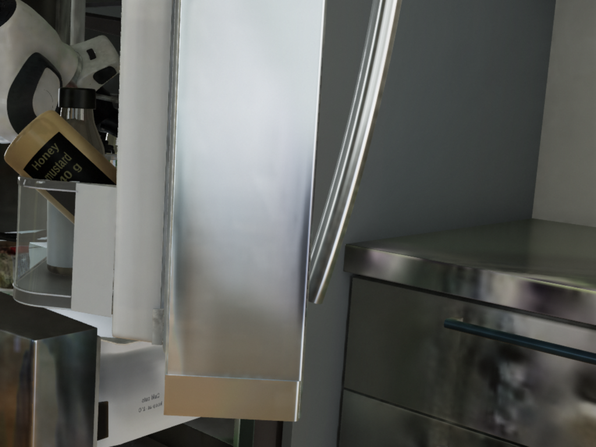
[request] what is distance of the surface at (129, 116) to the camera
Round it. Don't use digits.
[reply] fifty-nine centimetres
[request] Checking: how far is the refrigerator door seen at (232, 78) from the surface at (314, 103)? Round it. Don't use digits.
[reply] six centimetres
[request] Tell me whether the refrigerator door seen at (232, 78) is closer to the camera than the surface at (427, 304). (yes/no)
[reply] yes
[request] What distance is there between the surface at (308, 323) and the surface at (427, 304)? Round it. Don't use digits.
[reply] sixteen centimetres
